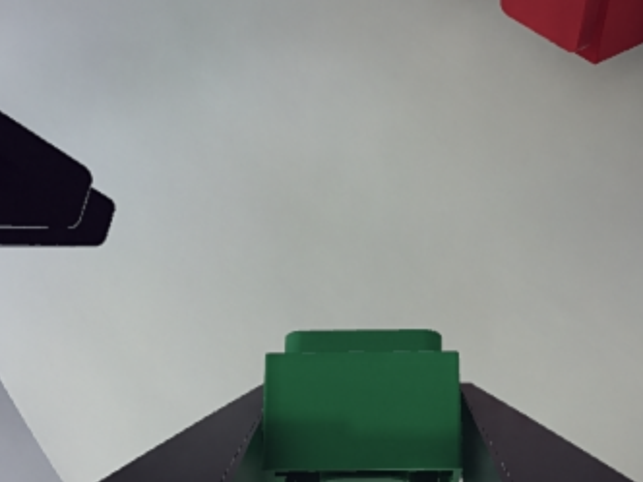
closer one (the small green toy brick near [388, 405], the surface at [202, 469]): The surface at [202, 469]
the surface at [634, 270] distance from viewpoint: 12.4 inches
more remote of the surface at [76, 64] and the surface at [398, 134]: The surface at [76, 64]
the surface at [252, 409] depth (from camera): 7.3 inches
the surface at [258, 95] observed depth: 17.6 inches
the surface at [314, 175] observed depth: 17.2 inches
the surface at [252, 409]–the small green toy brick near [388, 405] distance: 0.9 inches
